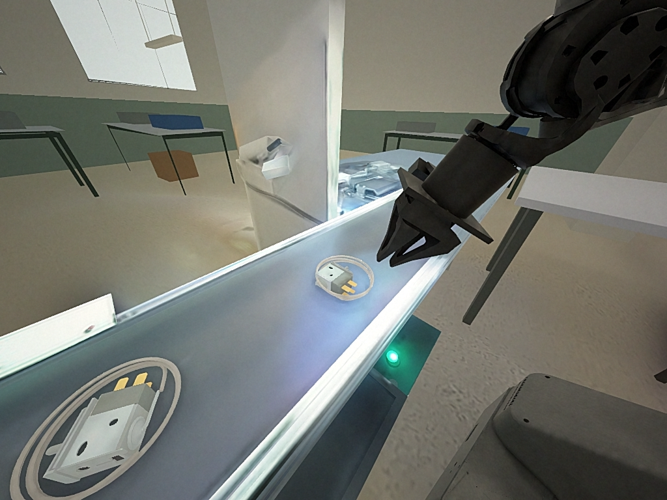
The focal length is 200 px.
Along the viewing direction, how far away is the boxy electrical component at (103,435)? (in cm) 13.5 cm
hey which is further back, point (618,48) or point (485,476) point (485,476)
How far off is the boxy electrical component at (103,435) from point (485,476)? (in cm) 79.8 cm
